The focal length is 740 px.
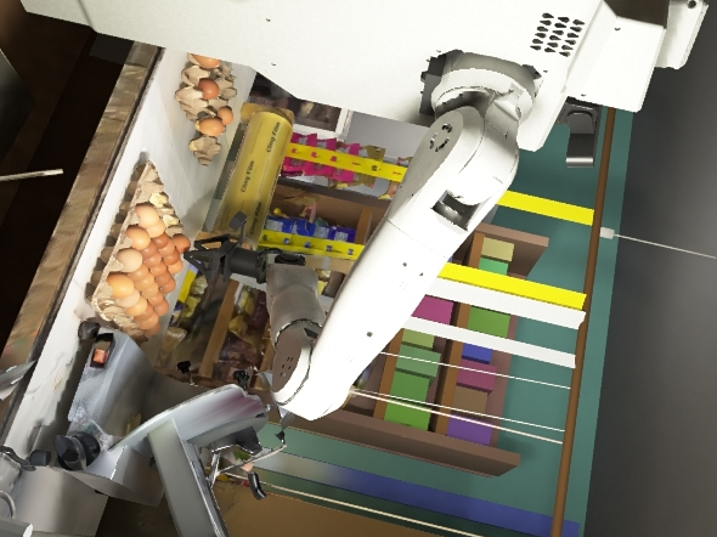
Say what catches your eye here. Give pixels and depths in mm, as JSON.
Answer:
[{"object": "large paper egg tray", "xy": [150, 175], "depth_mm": 1350}, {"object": "brown egg", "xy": [119, 286], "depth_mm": 1277}, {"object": "grey machine", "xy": [91, 446], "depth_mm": 1204}, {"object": "small paper egg tray", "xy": [190, 74], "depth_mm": 1516}]

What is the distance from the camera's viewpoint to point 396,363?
9.794ft

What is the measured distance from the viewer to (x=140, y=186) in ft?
4.38

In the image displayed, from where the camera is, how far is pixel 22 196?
1.89 m

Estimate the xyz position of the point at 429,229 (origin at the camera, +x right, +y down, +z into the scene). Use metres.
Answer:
(0.099, -0.055, 1.025)

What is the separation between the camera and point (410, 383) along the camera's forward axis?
2957 mm

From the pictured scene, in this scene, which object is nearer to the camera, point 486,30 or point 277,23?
point 486,30

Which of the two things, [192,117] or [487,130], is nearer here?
[487,130]

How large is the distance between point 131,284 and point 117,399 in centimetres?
21.0

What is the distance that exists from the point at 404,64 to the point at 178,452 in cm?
70.5

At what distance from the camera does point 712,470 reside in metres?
2.37

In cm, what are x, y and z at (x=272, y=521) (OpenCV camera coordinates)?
(-19.2, 56.9, 165.1)

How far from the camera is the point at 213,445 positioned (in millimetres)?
1455

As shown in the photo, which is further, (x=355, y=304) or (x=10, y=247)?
(x=10, y=247)

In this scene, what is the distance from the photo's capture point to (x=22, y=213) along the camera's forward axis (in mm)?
1875

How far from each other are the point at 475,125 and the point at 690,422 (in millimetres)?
2049

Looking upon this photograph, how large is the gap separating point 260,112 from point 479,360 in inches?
59.70

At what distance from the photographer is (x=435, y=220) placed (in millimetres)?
1021
